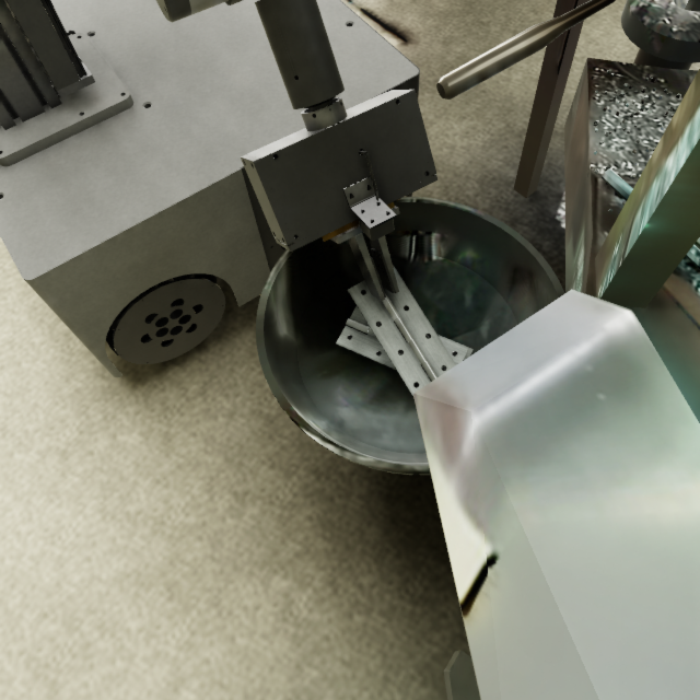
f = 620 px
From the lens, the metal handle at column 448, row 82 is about 59.8 cm away.
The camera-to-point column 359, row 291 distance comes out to 62.8 cm.
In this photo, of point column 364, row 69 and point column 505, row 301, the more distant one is point column 364, row 69.
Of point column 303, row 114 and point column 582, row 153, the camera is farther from point column 582, row 153.
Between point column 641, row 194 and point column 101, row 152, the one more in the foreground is point column 641, row 194.
